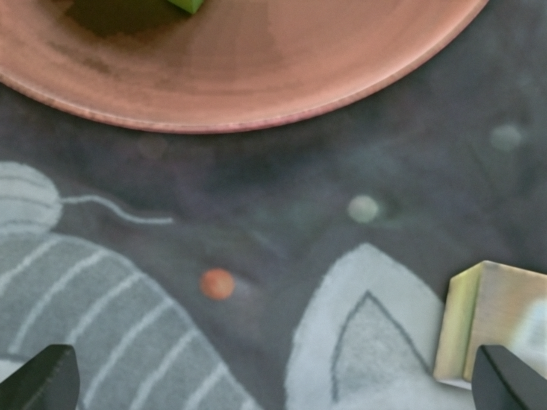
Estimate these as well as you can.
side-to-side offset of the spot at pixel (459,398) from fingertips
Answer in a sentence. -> I'd say 4.9 cm to the right.
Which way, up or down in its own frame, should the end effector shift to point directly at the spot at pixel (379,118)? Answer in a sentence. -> In the gripper's frame, the vertical direction toward the spot at pixel (379,118) is up.
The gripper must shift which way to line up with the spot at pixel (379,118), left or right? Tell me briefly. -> My answer: right.
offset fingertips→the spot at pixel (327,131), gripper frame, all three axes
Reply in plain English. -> 1.5 cm to the right, 1.2 cm up and 8.8 cm forward from the fingertips.
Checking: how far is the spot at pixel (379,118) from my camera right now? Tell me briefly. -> Roughly 19.0 cm from the viewpoint.
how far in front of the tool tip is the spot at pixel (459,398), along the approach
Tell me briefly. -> 3.8 cm forward.
